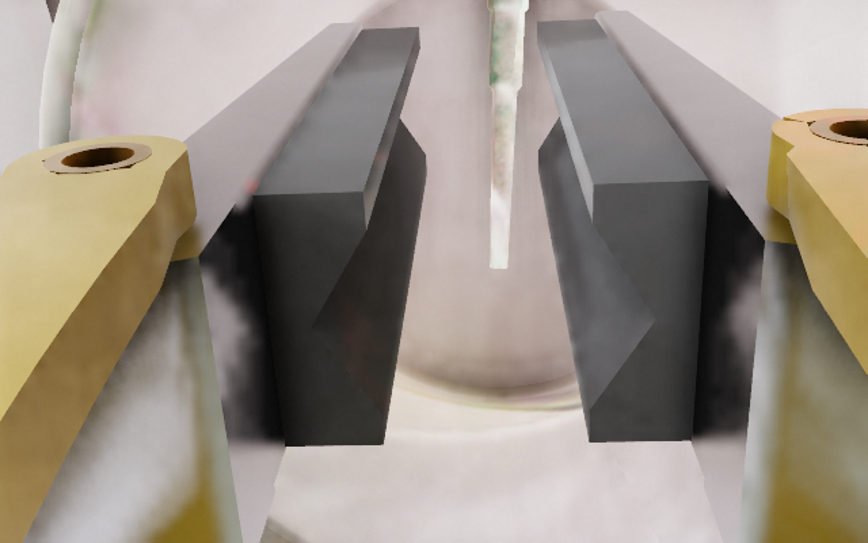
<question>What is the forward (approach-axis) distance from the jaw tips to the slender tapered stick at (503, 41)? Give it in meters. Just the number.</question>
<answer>0.047</answer>
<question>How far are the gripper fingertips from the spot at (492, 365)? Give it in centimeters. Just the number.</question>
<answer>6.8</answer>
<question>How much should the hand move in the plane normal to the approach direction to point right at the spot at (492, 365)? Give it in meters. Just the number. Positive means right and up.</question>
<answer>[+0.004, -0.058]</answer>
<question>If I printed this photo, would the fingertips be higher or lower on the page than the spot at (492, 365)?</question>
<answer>higher</answer>
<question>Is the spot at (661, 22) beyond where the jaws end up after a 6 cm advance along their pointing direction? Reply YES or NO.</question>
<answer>NO</answer>
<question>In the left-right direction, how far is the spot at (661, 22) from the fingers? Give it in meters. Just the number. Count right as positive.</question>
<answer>+0.029</answer>
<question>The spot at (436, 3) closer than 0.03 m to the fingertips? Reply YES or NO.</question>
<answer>NO</answer>
